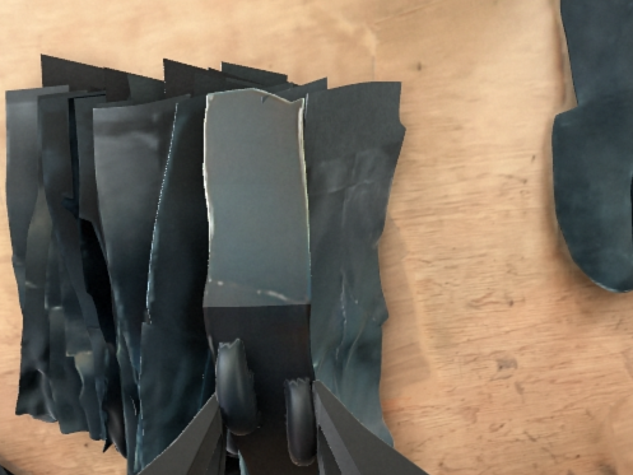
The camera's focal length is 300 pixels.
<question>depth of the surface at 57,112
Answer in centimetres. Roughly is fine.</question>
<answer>14 centimetres</answer>
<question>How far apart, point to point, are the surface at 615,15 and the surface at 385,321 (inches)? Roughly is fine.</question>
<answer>9 inches</answer>
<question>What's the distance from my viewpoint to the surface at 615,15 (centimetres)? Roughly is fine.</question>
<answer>24 centimetres</answer>
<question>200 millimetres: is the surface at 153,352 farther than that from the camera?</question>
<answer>No</answer>
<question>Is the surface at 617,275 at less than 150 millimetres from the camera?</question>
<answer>No</answer>
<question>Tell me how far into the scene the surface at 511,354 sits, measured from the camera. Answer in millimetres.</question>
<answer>225 millimetres</answer>
